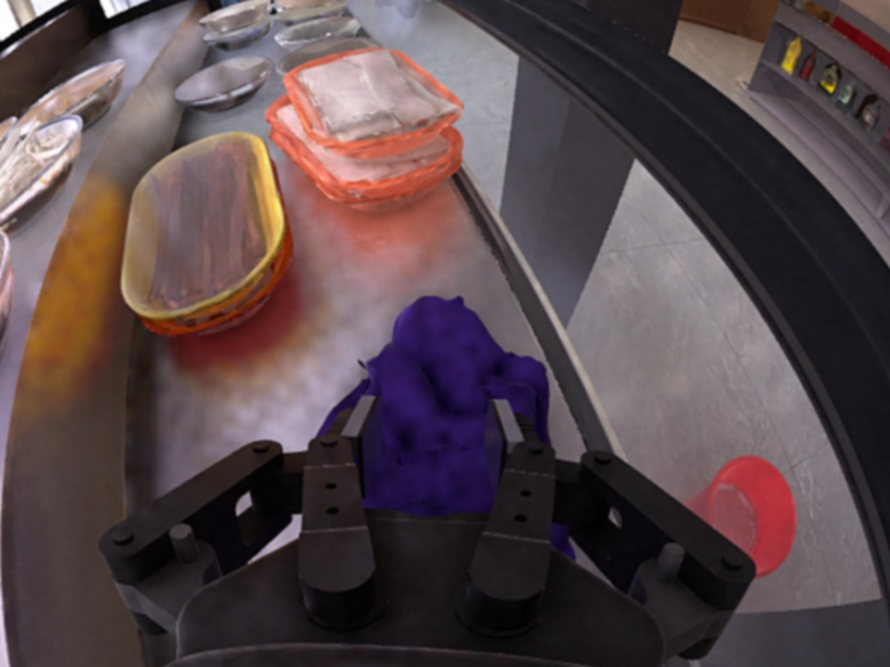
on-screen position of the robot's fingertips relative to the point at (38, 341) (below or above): below
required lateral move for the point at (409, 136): left
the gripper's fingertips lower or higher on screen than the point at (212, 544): higher
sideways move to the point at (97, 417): 21 centimetres to the left
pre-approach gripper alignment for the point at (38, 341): 21 centimetres to the left and 3 centimetres up
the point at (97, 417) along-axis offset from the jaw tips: 4 centimetres
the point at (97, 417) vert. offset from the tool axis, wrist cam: 3 centimetres down
